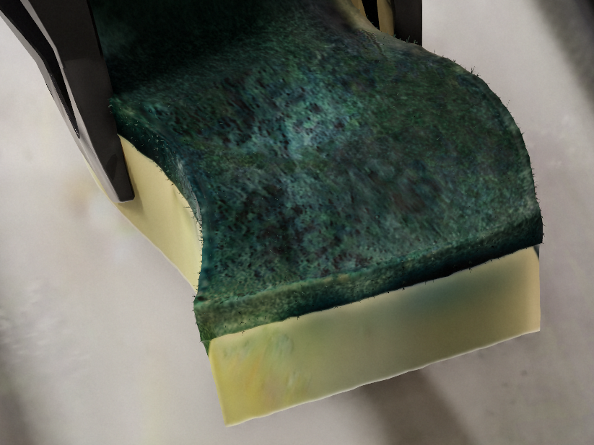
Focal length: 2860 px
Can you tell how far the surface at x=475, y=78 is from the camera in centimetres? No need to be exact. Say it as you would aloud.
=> Fifty-five centimetres
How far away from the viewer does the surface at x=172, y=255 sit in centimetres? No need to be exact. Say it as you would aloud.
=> Fifty-seven centimetres
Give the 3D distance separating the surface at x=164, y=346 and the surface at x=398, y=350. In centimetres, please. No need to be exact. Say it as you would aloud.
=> Seven centimetres
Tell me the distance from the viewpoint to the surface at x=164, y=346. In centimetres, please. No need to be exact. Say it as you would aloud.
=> Fifty-nine centimetres
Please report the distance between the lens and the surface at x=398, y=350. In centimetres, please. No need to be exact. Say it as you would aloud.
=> Fifty-four centimetres
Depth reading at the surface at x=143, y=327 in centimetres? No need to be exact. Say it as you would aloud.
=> Fifty-nine centimetres
